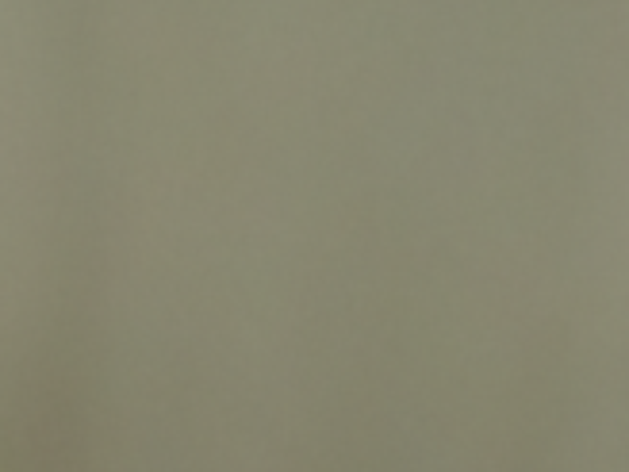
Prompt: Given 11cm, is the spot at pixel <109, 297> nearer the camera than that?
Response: yes

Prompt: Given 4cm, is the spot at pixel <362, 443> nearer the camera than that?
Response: no

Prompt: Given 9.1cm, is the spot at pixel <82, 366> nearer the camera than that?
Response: yes

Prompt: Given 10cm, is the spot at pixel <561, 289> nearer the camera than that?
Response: yes

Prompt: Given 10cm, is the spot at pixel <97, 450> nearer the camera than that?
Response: yes

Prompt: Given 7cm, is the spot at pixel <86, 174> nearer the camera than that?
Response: yes

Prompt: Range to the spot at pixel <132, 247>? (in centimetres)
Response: about 6.0cm

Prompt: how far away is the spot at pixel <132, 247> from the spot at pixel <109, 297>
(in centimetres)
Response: about 0.2cm

